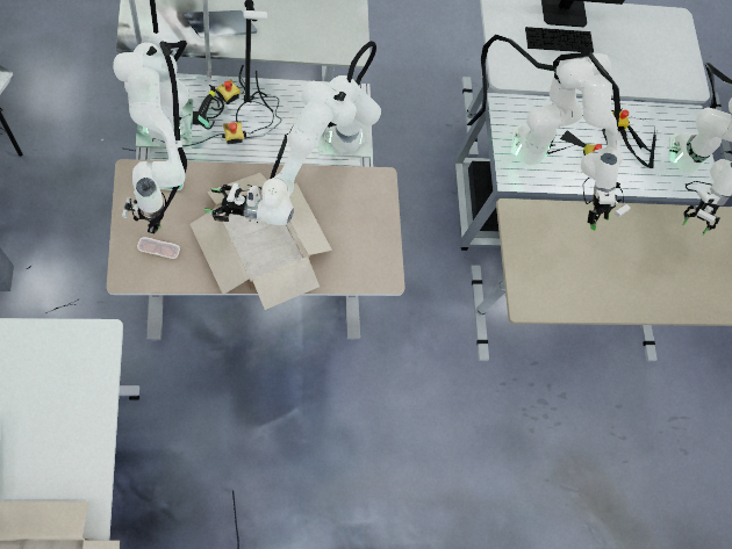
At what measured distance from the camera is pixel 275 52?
374.1 cm

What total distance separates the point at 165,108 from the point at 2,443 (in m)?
1.461

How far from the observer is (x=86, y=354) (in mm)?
2957

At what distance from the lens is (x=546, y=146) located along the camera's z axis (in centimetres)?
360.8

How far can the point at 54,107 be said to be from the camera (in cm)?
427.9

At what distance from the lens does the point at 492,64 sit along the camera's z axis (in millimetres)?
3929

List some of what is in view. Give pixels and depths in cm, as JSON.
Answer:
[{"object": "pink glasses case", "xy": [151, 243], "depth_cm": 311.3}, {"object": "brown cardboard box", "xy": [228, 274], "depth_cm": 308.7}]

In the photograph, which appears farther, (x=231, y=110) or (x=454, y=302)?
(x=454, y=302)

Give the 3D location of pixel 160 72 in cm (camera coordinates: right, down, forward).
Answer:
(-74.4, -73.3, 281.7)

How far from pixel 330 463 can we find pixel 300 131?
1741 mm

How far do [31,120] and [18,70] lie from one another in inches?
13.08

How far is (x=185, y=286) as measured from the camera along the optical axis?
3.109 metres

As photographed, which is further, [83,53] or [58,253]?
[83,53]

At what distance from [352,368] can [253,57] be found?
1.625m

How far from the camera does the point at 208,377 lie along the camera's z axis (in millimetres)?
3888

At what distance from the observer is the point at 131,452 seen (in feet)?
12.166

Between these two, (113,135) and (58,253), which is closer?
(58,253)

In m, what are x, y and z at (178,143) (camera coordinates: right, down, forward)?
(-0.689, -0.482, 2.854)
